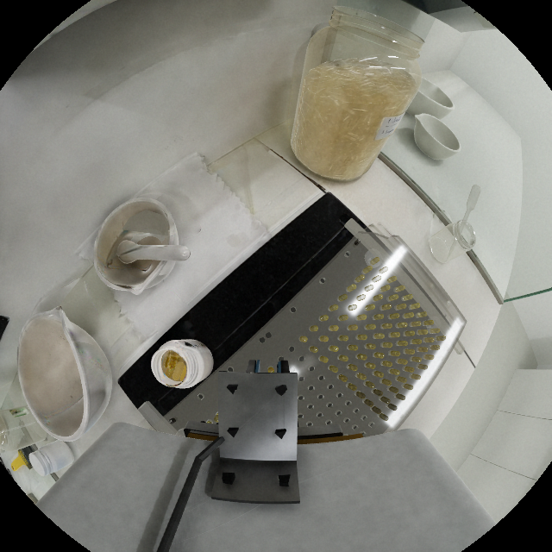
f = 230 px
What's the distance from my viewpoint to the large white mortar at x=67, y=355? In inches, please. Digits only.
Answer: 9.2
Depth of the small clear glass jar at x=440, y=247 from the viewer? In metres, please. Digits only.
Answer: 0.305
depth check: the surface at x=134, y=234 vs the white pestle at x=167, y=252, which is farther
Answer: surface at x=134, y=234
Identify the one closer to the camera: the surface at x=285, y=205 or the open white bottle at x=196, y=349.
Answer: open white bottle at x=196, y=349
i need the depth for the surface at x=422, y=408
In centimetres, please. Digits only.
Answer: 26.7
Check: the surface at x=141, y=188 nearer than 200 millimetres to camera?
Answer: nope
